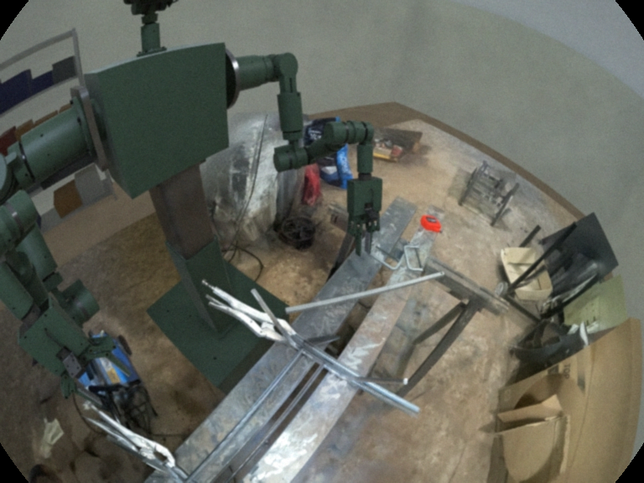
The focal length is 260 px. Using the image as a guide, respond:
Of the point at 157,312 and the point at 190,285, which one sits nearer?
the point at 190,285

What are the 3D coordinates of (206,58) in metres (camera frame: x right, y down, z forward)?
(-0.252, -0.400, 0.435)

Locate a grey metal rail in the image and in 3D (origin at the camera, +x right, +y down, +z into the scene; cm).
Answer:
[368, 389], at (10.2, 32.6, 50.7)

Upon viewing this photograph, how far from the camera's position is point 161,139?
1.504 ft

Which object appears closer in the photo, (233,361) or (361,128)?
(361,128)

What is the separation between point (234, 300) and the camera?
0.551 meters

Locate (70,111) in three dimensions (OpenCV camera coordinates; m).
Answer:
(-0.474, -0.246, 0.285)

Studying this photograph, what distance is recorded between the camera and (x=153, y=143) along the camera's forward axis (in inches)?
17.60

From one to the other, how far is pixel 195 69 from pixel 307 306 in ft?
2.029

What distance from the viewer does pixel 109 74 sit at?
0.923ft

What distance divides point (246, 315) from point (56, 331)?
0.392m

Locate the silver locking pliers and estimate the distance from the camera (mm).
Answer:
[148,446], 321 mm

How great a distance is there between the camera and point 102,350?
30.1 cm

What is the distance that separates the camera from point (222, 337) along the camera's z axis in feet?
3.627

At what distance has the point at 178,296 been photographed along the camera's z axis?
1.219m

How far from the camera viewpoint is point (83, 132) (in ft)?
1.028

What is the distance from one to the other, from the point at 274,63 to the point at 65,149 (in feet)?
1.989

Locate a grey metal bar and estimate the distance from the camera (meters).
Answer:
[368, 293], 0.689 meters

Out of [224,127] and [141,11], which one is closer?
[141,11]

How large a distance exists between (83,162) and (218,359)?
3.183 ft
